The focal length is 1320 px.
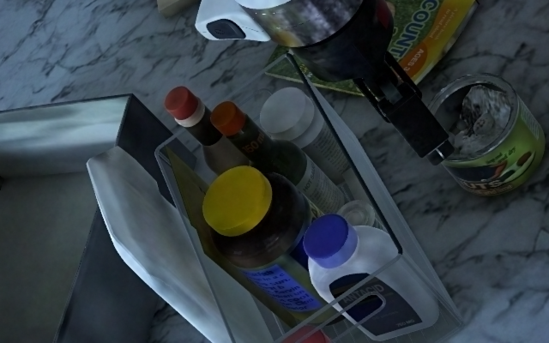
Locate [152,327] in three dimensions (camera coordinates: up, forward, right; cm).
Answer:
(-14.4, 121.5, -11.3)

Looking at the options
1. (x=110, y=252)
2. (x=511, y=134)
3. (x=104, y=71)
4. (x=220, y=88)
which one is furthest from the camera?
(x=104, y=71)

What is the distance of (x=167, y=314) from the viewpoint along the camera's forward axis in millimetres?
1214

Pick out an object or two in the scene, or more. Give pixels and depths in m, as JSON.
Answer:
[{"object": "open green can", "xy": [496, 133], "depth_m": 1.088}]

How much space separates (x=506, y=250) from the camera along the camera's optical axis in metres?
1.061

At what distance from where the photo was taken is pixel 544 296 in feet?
3.352

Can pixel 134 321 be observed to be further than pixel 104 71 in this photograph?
No

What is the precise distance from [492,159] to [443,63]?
0.566 feet

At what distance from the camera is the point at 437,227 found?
110.7 cm

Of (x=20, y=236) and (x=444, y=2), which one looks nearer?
(x=444, y=2)

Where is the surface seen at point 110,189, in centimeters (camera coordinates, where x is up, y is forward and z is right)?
(-1.4, 100.9, -12.6)

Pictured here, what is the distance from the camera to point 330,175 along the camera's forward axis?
116.1 cm

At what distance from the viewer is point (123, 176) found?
104.8 cm

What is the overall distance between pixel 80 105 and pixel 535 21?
1.409 feet

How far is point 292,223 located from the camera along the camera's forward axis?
101.0 centimetres

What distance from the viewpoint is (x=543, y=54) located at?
3.756 feet

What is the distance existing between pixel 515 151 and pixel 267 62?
0.335 meters

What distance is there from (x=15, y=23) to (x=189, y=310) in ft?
2.358
